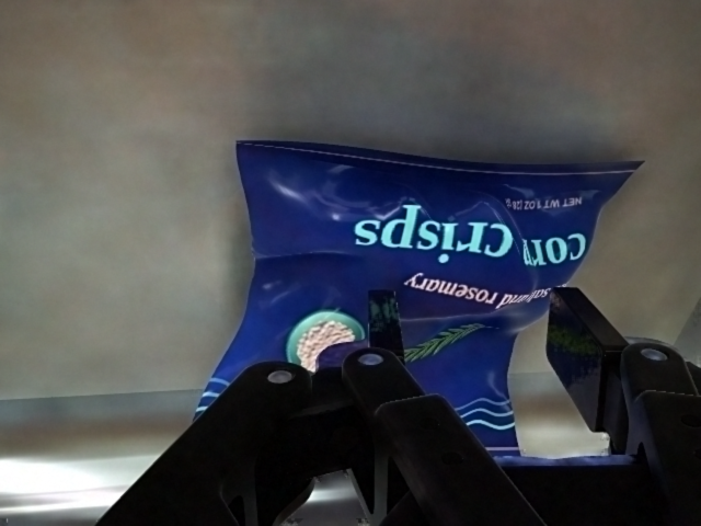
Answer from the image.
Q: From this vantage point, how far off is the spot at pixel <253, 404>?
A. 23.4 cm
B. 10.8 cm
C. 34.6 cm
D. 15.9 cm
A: B
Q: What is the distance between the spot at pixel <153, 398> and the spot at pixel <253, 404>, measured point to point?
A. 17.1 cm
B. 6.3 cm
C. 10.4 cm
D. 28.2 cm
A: A
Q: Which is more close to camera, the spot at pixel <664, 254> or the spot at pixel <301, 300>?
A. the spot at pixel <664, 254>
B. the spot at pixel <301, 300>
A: B
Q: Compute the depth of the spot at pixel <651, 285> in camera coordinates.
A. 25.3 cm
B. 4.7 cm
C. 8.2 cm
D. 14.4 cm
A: A
